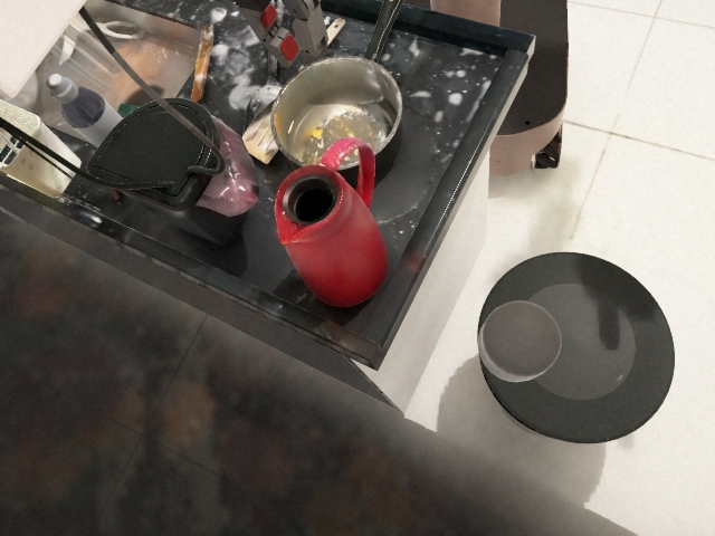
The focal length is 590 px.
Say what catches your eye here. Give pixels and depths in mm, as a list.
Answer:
- grey disc (528, 351): 428 mm
- red thermos jug (311, 213): 683 mm
- steel sink (171, 28): 1067 mm

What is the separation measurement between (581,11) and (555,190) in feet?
2.00

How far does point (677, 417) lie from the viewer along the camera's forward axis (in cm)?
133.9

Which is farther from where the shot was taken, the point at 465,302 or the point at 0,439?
the point at 0,439

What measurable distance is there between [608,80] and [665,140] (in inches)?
9.45

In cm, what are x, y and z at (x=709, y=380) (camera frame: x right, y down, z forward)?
(81.3, 25.9, 135.3)

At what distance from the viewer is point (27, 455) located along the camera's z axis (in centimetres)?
161.0

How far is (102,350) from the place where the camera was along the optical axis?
66.10 inches

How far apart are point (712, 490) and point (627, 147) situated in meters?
0.87

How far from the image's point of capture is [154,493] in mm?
1507

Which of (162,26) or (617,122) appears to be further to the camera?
(617,122)

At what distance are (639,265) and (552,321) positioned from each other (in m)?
1.18

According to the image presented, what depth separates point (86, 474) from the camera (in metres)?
1.56

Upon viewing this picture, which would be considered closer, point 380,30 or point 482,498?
point 380,30

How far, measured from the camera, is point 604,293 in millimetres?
1081

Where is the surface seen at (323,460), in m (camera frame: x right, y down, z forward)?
(-0.085, 0.478, 1.455)

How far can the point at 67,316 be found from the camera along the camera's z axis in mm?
1740

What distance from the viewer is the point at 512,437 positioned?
139.1cm
